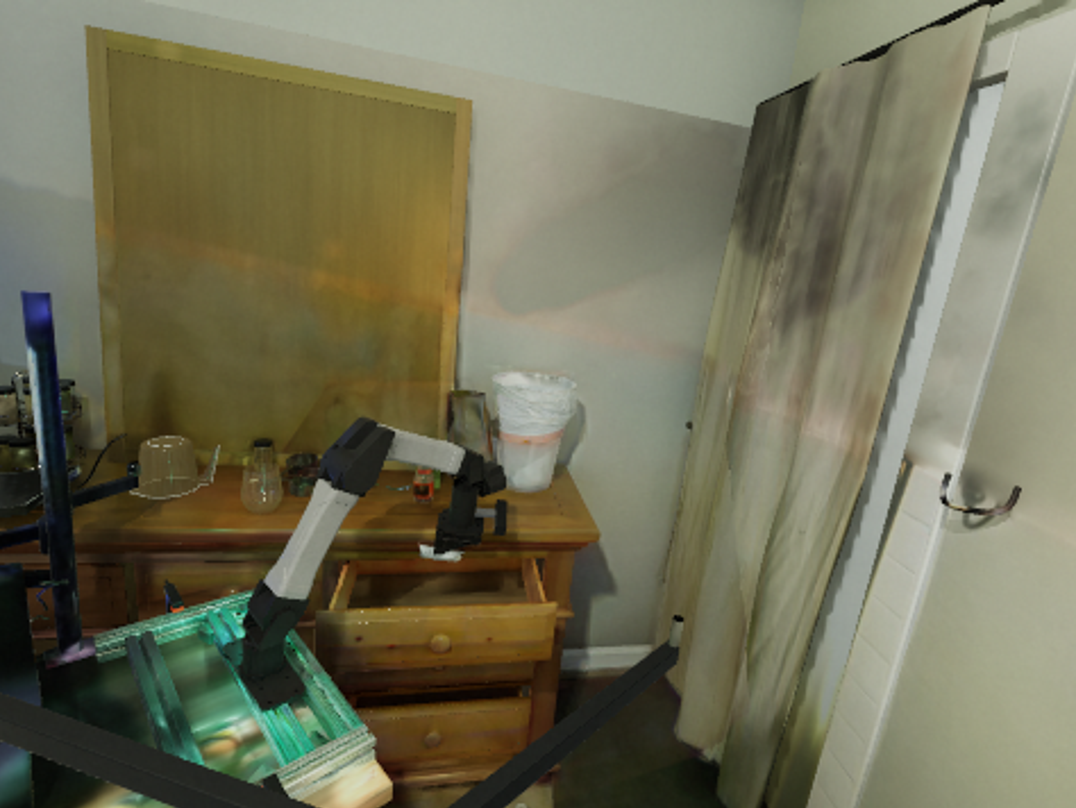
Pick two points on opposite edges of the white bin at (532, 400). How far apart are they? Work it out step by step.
Physical span ~ 38.1 cm
Edge pixels: (535, 372), (535, 492)
Span in the image = 492 - 372 = 120 px
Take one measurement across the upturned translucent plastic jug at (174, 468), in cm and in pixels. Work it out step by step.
Physical span ~ 14.6 cm
Edge pixels: (168, 496), (182, 438)
Span in the image = sqrt((182 - 168)**2 + (496 - 438)**2) = 60 px
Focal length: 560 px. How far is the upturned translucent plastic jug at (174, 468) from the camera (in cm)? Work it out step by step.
Distance = focal length * physical span / span in the image = 560 * 14.6 / 60 = 136.3 cm
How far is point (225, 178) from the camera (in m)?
1.464
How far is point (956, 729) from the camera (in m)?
1.106
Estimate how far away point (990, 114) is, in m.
1.139
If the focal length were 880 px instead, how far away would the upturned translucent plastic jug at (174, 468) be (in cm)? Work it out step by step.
Distance = focal length * physical span / span in the image = 880 * 14.6 / 60 = 214.1 cm
